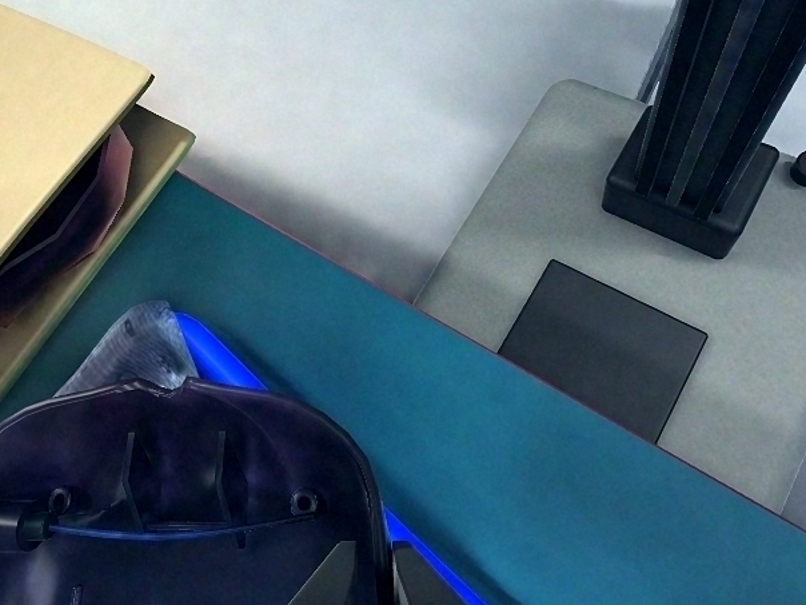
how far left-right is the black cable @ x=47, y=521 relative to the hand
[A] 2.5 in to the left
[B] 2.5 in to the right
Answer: A
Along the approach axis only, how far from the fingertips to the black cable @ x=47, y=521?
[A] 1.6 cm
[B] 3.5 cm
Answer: A
